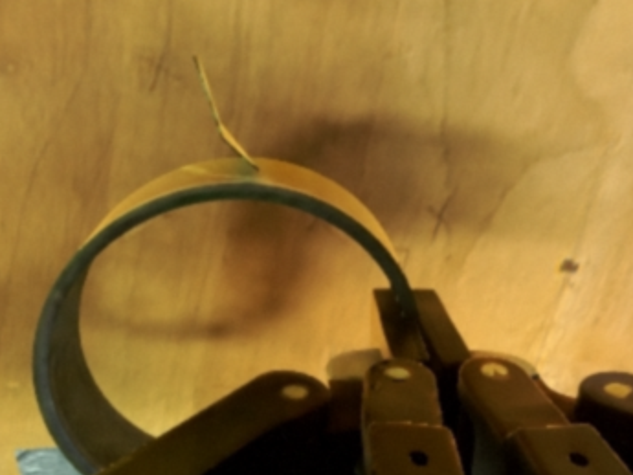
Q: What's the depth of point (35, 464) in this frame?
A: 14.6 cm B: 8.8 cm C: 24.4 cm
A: C
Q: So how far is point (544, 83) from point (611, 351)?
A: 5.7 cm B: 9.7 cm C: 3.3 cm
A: B
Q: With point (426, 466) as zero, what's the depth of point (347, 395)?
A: 3.4 cm
